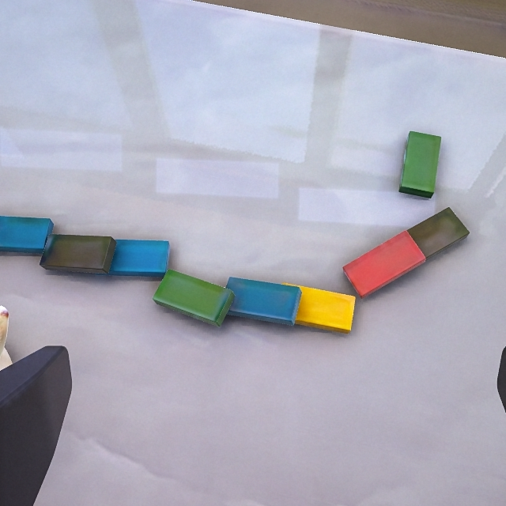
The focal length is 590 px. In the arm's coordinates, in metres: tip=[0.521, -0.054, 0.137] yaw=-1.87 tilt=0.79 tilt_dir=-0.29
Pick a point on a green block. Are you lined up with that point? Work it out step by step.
Green block: at (183, 301)
Where the gripper would land if lowered straight down: (267, 459)
Gap right in the image ≈ -0.047 m
Gap up in the image ≈ 0.086 m
Image right, in the arm's axes = (cos(yaw), sin(yaw)) = (cos(-1.87), sin(-1.87)) = (-0.295, -0.956)
Image up, in the arm's axes = (-sin(yaw), cos(yaw)) = (0.956, -0.295)
Move = gap right × image right + gap up × image up = -0.047 × (-0.295, -0.956) + 0.086 × (0.956, -0.295) = (0.096, 0.020) m
Goal = tip + move = (0.521, -0.054) + (0.096, 0.020) = (0.617, -0.034) m
Length of the move = √(0.096² + 0.020²) = 0.098 m
Lined up (within 0.02 m)? 0.098 ≥ 0.02, so no
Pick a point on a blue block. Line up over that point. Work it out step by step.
Blue block: at (258, 304)
Where the gripper would land if lowered straight down: (267, 459)
Gap right in the image ≈ -0.005 m
Gap up in the image ≈ 0.083 m
Image right, in the arm's axes = (cos(yaw), sin(yaw)) = (cos(-1.87), sin(-1.87)) = (-0.295, -0.956)
Image up, in the arm's axes = (-sin(yaw), cos(yaw)) = (0.956, -0.295)
Move = gap right × image right + gap up × image up = -0.005 × (-0.295, -0.956) + 0.083 × (0.956, -0.295) = (0.081, -0.020) m
Goal = tip + move = (0.521, -0.054) + (0.081, -0.020) = (0.602, -0.074) m
Length of the move = √(0.081² + (-0.020)²) = 0.083 m
Already lined up (within 0.02 m)? 0.083 ≥ 0.02, so no
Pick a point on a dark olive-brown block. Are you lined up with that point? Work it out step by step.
Dark olive-brown block: at (69, 258)
Where the gripper would land if lowered straight down: (267, 459)
Gap right in the image ≈ -0.116 m
Gap up in the image ≈ 0.112 m
Image right, in the arm's axes = (cos(yaw), sin(yaw)) = (cos(-1.87), sin(-1.87)) = (-0.295, -0.956)
Image up, in the arm's axes = (-sin(yaw), cos(yaw)) = (0.956, -0.295)
Move = gap right × image right + gap up × image up = -0.116 × (-0.295, -0.956) + 0.112 × (0.956, -0.295) = (0.141, 0.078) m
Goal = tip + move = (0.521, -0.054) + (0.141, 0.078) = (0.662, 0.024) m
Length of the move = √(0.141² + 0.078²) = 0.161 m
Lined up (within 0.02 m)? 0.161 ≥ 0.02, so no
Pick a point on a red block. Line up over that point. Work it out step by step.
Red block: at (371, 268)
Where the gripper would land if lowered straight down: (267, 459)
Gap right in the image ≈ 0.062 m
Gap up in the image ≈ 0.107 m
Image right, in the arm's axes = (cos(yaw), sin(yaw)) = (cos(-1.87), sin(-1.87)) = (-0.295, -0.956)
Image up, in the arm's axes = (-sin(yaw), cos(yaw)) = (0.956, -0.295)
Move = gap right × image right + gap up × image up = 0.062 × (-0.295, -0.956) + 0.107 × (0.956, -0.295) = (0.084, -0.091) m
Goal = tip + move = (0.521, -0.054) + (0.084, -0.091) = (0.605, -0.145) m
Length of the move = √(0.084² + (-0.091)²) = 0.124 m
Already lined up (within 0.02 m)? 0.124 ≥ 0.02, so no
